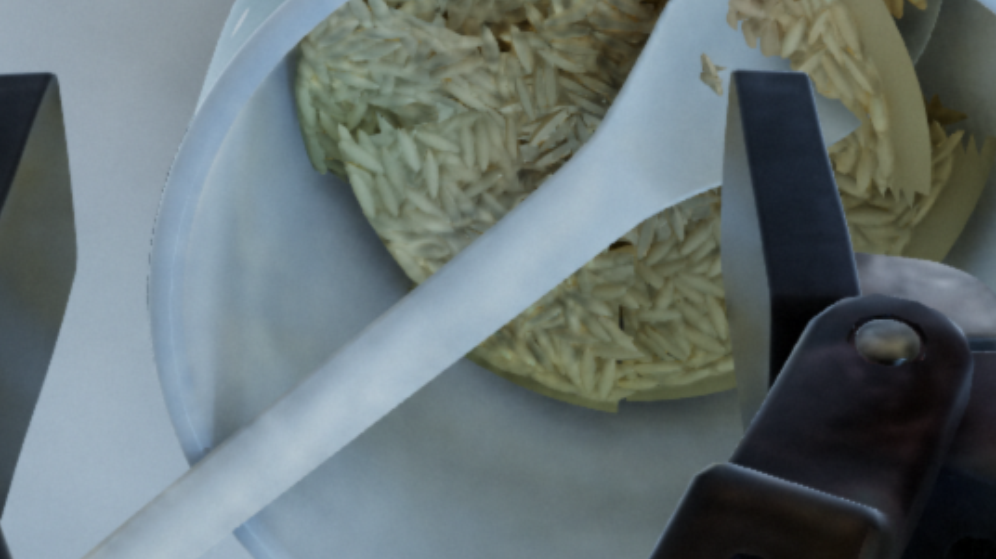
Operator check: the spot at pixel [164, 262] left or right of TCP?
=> Left
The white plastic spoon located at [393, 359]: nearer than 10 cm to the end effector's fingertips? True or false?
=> True
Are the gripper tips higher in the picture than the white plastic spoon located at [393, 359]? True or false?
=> True
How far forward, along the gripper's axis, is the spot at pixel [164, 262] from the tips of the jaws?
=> 2.9 cm
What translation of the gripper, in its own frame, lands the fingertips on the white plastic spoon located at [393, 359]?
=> Left by 0.4 cm / down by 5.8 cm / forward by 3.8 cm
